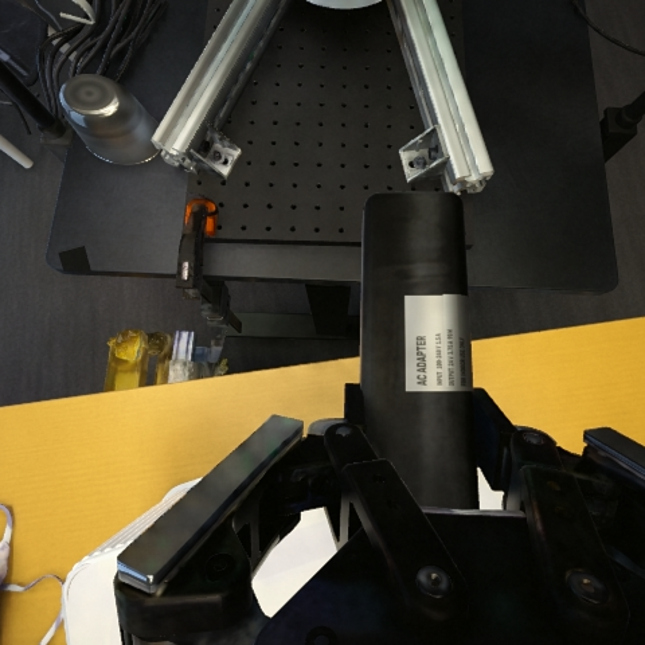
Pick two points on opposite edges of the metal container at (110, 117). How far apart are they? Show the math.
Physical size ~ 7.3 cm
Edge pixels: (84, 142), (134, 97)
Size in pixels = sqrt((134 - 84)**2 + (142 - 97)**2) = 67 px
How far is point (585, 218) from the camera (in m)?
0.446
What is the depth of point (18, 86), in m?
0.388
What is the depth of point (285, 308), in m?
1.177
